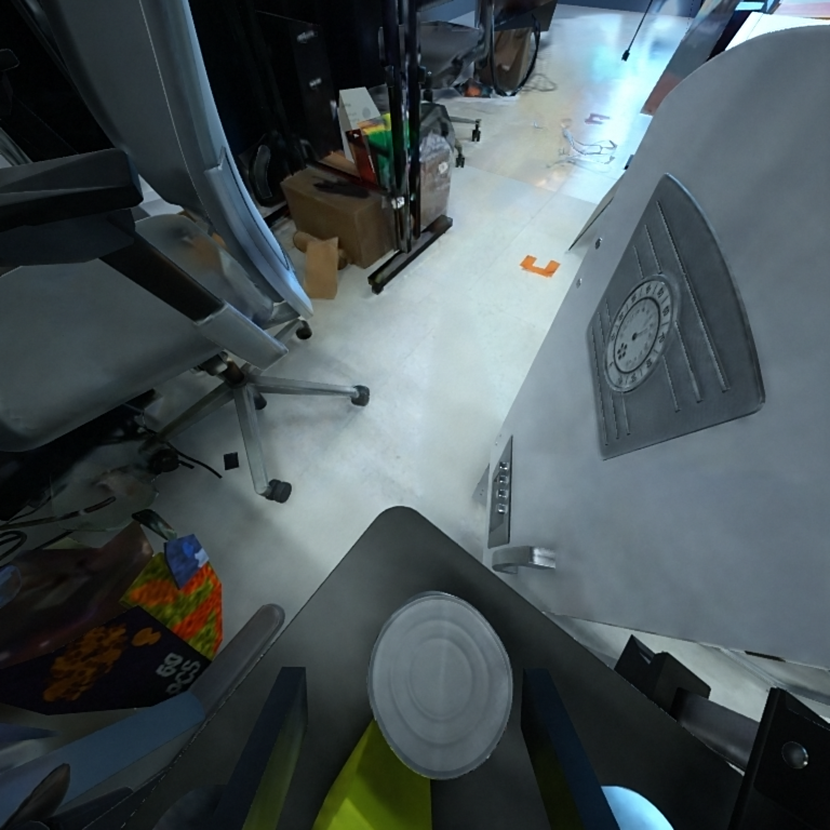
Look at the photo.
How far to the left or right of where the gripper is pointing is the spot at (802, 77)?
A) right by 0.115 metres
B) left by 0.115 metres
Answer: A) right by 0.115 metres
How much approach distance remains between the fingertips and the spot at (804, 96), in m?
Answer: 0.010 metres
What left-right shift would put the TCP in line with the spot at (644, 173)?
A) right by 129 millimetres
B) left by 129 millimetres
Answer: A) right by 129 millimetres
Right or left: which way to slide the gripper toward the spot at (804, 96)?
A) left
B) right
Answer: B) right
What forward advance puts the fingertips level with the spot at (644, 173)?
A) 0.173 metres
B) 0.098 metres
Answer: B) 0.098 metres
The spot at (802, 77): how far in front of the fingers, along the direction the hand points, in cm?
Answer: 1.3 centimetres
